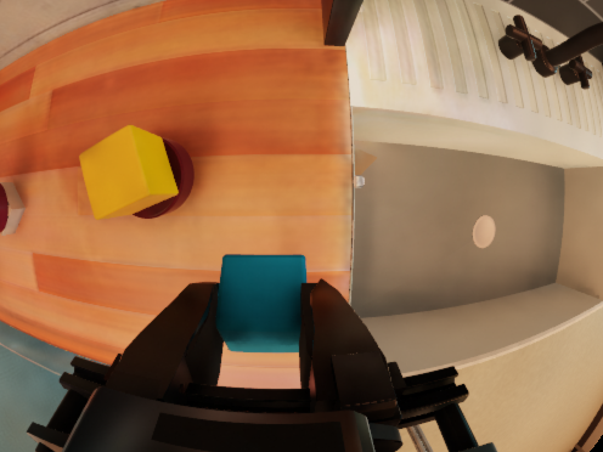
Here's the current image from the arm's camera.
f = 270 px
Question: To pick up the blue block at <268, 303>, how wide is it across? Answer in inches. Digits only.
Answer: 1.0

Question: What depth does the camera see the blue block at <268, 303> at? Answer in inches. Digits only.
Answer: 3.2

